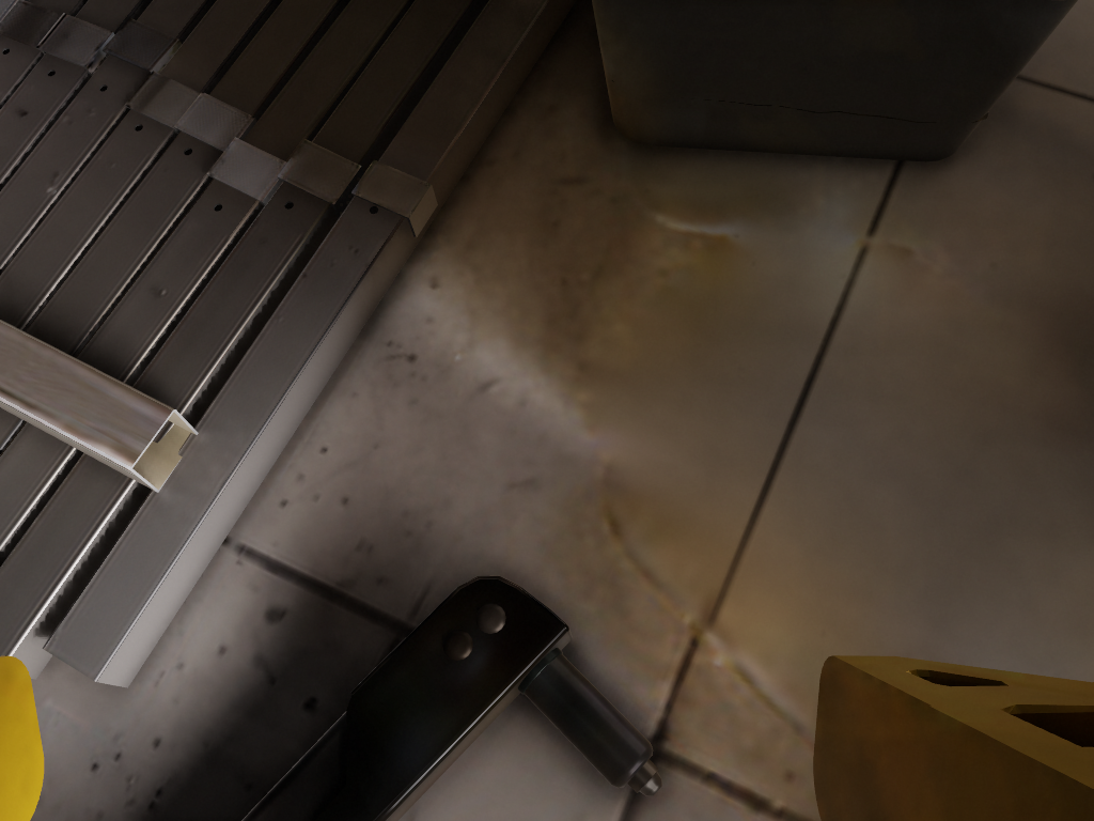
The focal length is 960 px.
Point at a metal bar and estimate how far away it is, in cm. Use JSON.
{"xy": [102, 108], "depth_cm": 38.8}
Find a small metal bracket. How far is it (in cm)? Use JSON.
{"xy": [31, 22], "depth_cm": 40.5}
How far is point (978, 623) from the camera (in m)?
0.316
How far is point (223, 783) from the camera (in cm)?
31.3
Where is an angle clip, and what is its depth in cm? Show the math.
Pixel: (255, 166)
Edges: (222, 154), (278, 186)
Size in the image = √((278 - 222)² + (186 - 154)²) = 64 px
Physical size ≈ 2.6 cm
Distance from the camera = focal length · physical size / size in the image = 960 · 2.6 / 64 = 39.0 cm
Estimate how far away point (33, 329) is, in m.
0.353
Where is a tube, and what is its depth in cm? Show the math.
Pixel: (114, 414)
Edges: (64, 442), (101, 372)
Size in the image = √((101 - 64)² + (442 - 372)²) = 79 px
Physical size ≈ 2.8 cm
Distance from the camera = focal length · physical size / size in the image = 960 · 2.8 / 79 = 34.0 cm
